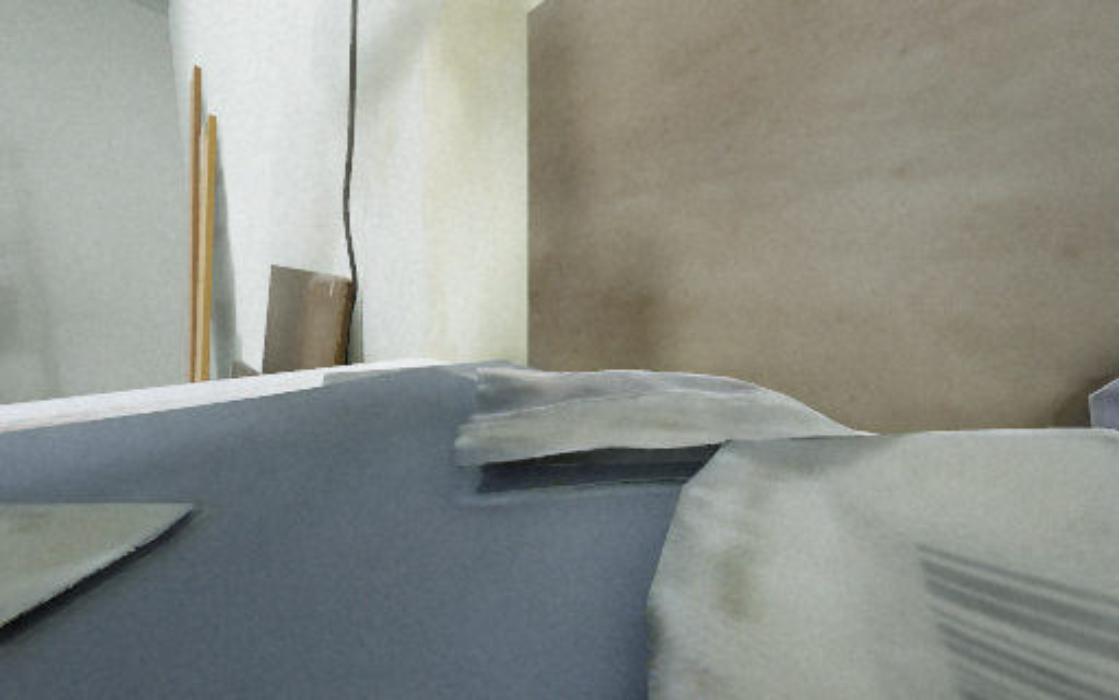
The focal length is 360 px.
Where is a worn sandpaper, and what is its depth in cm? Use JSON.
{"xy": [558, 416], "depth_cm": 10.6}
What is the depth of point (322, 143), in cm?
55.5
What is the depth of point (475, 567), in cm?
6.1
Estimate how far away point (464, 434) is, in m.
0.094
